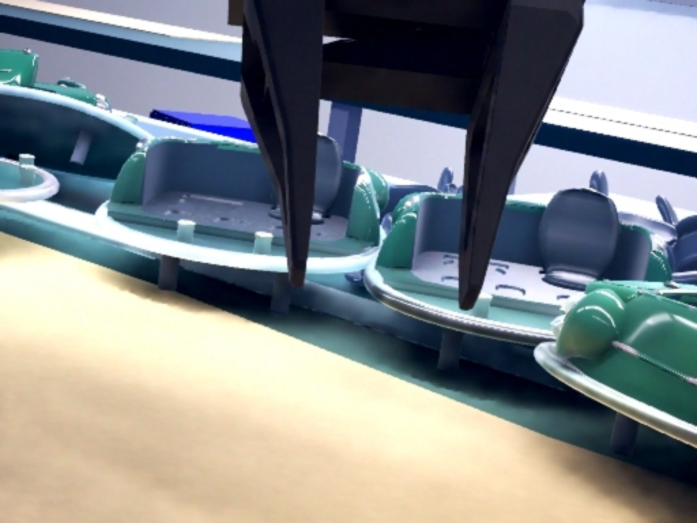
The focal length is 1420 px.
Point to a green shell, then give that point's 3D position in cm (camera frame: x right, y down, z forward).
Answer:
(36, 180), at (-16.6, -4.3, 75.5)

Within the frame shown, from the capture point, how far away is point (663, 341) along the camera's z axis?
47.3cm

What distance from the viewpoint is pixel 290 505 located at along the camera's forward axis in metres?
0.430

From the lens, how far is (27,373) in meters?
0.522

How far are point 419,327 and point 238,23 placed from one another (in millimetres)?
299

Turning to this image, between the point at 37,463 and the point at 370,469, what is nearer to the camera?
the point at 37,463

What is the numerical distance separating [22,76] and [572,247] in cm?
41.1

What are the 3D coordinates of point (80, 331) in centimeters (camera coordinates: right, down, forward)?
(-11.1, 2.9, 59.1)

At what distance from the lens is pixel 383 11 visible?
38.1 centimetres

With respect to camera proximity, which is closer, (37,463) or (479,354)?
(37,463)

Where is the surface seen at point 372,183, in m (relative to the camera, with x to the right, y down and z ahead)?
(0.013, -0.043, 0.773)

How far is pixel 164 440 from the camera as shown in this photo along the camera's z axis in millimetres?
472

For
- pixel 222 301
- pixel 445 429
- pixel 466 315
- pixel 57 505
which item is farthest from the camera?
pixel 222 301

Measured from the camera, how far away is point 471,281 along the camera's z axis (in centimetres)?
36.0

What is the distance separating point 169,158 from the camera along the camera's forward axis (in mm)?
770

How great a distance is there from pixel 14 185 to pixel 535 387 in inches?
11.43

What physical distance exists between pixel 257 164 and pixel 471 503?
0.361 m

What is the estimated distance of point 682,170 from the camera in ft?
6.890
